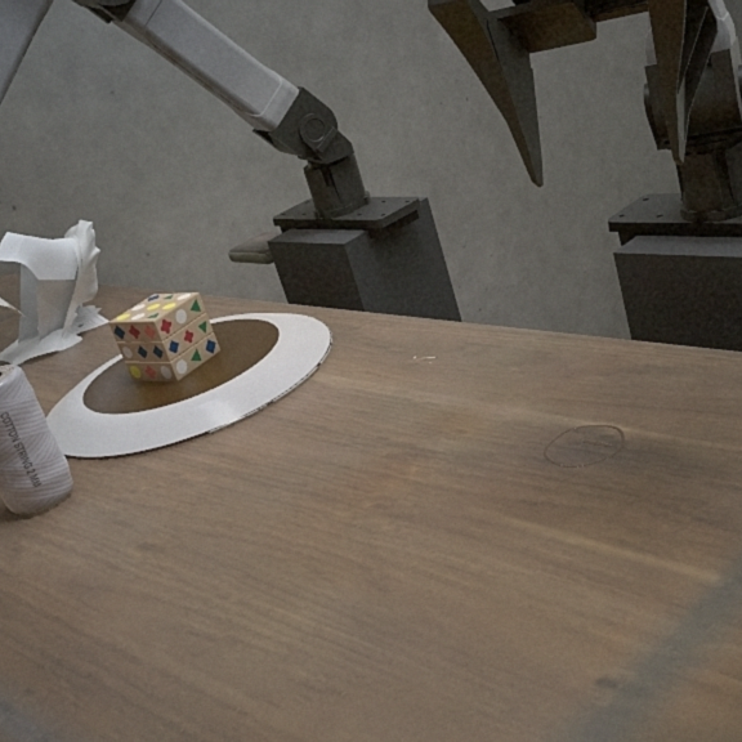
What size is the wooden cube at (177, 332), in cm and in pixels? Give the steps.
Real size ≈ 7.8 cm
Edge pixels: (122, 355), (208, 320)
Apparent size = √((208 - 122)² + (355 - 320)²) = 93 px
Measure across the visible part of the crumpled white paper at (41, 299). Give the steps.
Real size ≈ 11.9 cm
Edge pixels: (31, 235), (50, 351)
Apparent size = √((50 - 31)² + (351 - 235)²) = 118 px
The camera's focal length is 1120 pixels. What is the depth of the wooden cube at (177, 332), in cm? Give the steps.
Distance from the camera = focal length · real size / apparent size = 1120 · 7.8 / 93 = 93.9 cm
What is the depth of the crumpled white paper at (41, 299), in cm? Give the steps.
Distance from the camera = focal length · real size / apparent size = 1120 · 11.9 / 118 = 112.9 cm
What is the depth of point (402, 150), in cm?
202.8
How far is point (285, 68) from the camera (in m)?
1.840
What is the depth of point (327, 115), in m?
1.247
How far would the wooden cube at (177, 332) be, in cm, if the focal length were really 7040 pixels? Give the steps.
Distance from the camera = focal length · real size / apparent size = 7040 · 7.8 / 93 = 590.5 cm
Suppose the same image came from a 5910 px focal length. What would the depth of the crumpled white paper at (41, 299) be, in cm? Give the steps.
Distance from the camera = focal length · real size / apparent size = 5910 · 11.9 / 118 = 596.0 cm
